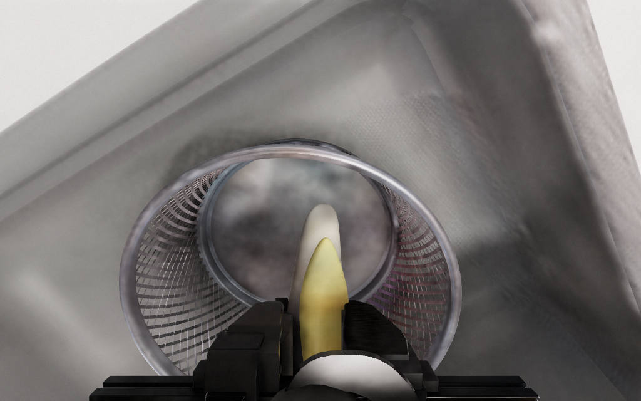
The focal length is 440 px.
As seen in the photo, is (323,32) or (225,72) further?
(323,32)

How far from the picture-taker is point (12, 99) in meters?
0.104

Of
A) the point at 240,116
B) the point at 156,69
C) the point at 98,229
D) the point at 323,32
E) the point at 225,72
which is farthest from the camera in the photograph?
the point at 98,229

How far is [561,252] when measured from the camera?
0.492ft

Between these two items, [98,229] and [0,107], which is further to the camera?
[98,229]

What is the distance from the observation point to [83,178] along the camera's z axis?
169 mm

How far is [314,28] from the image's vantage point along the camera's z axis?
0.454ft

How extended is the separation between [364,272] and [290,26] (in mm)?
120

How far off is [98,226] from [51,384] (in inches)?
2.90

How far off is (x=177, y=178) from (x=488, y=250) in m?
0.133

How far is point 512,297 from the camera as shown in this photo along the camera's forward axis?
0.638 ft

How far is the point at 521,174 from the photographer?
14.5 cm

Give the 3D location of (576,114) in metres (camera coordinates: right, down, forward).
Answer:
(0.056, -0.019, 0.097)

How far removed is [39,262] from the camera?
0.645 feet

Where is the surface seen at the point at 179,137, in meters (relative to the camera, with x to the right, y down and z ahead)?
(-0.053, -0.024, 0.168)

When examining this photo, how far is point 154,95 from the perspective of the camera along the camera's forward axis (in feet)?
0.319

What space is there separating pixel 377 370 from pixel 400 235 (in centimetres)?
9.4

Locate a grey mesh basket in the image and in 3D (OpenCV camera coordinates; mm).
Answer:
(272, 184), at (-19, -6, 178)
